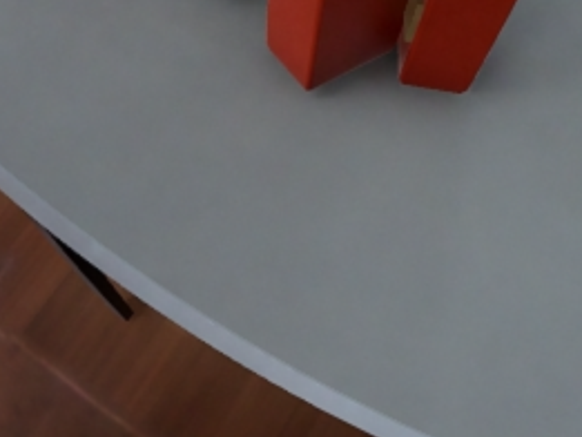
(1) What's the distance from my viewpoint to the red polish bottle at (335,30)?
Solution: 4.7 in
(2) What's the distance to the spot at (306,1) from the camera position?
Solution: 4.4 in
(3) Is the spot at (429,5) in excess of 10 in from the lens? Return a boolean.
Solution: false
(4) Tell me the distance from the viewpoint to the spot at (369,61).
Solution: 5.7 in
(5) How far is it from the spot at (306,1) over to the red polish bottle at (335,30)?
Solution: 0.5 in
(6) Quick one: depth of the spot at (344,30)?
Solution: 4.8 in
